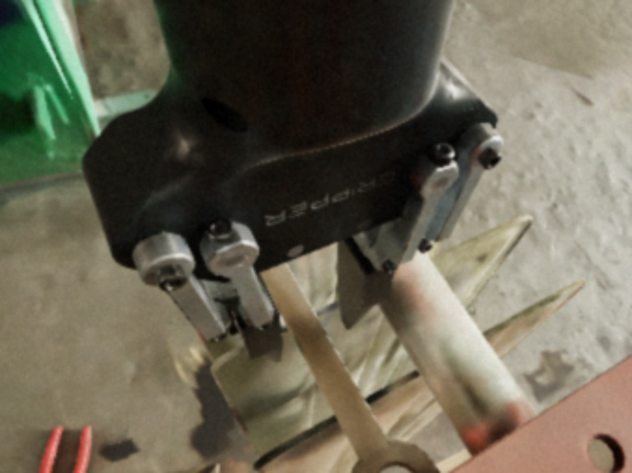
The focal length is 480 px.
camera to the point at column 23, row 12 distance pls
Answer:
0.634 meters
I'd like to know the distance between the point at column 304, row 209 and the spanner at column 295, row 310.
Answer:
0.109 meters
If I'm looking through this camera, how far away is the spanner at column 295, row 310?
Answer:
0.212 meters
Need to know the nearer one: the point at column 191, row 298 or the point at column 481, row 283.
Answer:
The point at column 191, row 298
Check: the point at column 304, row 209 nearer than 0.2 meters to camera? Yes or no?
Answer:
Yes
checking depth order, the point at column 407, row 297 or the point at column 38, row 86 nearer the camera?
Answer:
The point at column 407, row 297
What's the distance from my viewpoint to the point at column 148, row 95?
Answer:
0.968 meters
